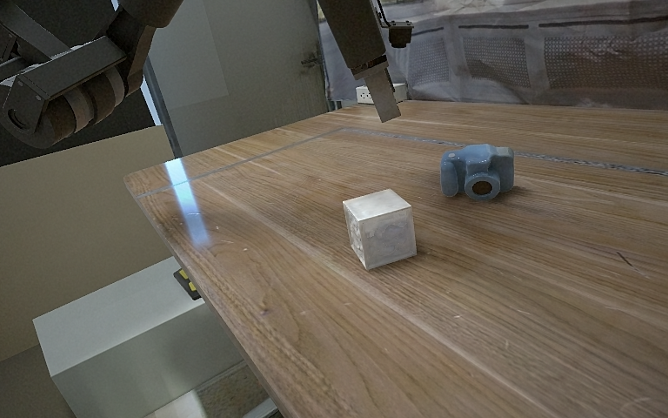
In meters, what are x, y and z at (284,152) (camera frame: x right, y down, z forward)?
(-0.101, -0.116, 0.815)

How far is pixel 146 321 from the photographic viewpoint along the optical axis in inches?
52.31

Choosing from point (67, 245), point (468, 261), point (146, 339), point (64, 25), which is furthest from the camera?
point (67, 245)

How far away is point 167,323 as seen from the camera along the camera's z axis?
1319mm

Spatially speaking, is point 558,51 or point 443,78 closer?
point 558,51

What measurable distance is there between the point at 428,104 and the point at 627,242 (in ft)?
2.335

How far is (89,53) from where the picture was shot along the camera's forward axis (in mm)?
441

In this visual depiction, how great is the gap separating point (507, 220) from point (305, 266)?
0.213 metres

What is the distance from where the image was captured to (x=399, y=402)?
23.7 cm

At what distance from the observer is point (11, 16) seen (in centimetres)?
42.5

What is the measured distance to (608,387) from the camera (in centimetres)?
22.2

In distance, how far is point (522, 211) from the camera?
1.378 feet

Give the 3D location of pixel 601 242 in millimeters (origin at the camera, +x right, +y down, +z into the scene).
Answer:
(234, 29, 345)

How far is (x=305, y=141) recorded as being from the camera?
34.27 inches

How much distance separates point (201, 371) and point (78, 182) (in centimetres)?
104.8

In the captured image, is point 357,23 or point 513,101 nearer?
point 357,23

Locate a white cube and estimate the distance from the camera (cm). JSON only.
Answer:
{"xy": [365, 218], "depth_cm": 35.2}

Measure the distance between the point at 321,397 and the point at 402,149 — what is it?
1.681 ft
